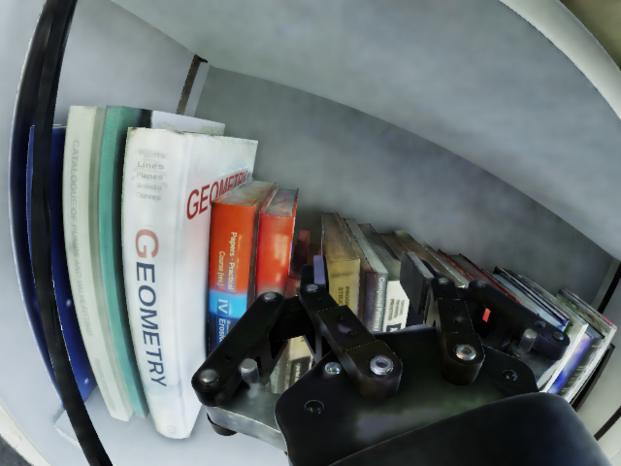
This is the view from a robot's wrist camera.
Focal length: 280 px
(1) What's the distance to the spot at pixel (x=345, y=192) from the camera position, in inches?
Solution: 14.7
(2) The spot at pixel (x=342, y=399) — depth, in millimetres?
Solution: 64
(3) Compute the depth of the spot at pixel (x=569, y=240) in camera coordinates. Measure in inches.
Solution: 15.0
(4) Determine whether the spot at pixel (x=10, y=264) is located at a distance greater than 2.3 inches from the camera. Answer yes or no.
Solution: Yes.
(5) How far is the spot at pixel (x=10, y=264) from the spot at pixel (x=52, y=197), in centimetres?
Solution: 6.2
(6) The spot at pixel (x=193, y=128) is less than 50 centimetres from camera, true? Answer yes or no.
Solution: Yes.
